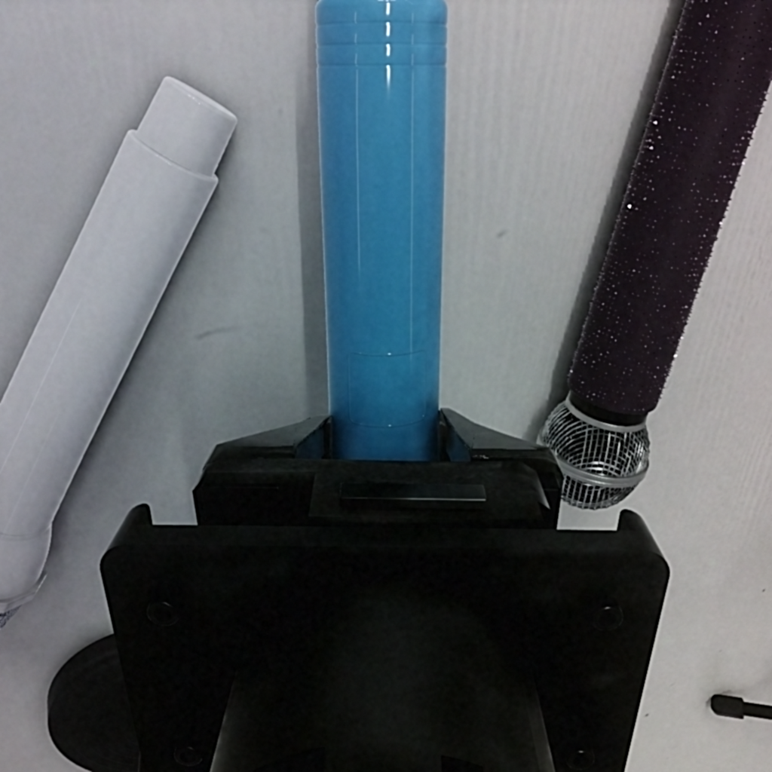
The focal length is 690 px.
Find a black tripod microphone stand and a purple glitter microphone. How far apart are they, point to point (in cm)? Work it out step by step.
Black tripod microphone stand: pixel (721, 702), depth: about 51.4 cm
Purple glitter microphone: pixel (734, 43), depth: about 23.2 cm
Difference in the image plane: about 37.4 cm
Depth difference = 51.4 - 23.2 = 28.2 cm
Distance = sqrt(difference in the image plane^2 + depth difference^2) = sqrt(37.4^2 + 28.2^2) = 46.8 cm
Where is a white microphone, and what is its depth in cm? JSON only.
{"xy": [99, 291], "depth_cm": 22.7}
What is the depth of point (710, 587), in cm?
45.0
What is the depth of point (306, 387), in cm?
30.3
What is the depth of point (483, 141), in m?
0.265
